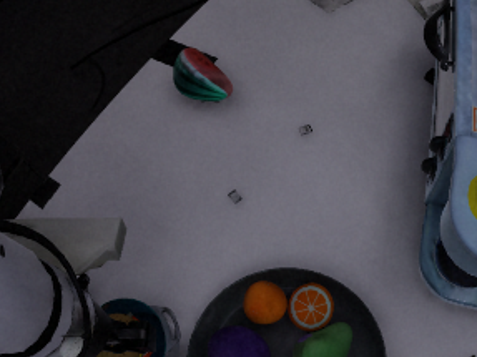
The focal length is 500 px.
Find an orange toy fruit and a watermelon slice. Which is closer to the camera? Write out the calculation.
Orange toy fruit: at (256, 308), depth ≈ 61.0 cm
Watermelon slice: at (200, 68), depth ≈ 73.8 cm
Depths: 61.0 < 73.8
Closer: orange toy fruit
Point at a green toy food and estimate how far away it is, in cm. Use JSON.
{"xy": [331, 341], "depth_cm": 57.7}
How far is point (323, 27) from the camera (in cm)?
82.0
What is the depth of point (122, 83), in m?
1.77
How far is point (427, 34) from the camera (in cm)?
57.7
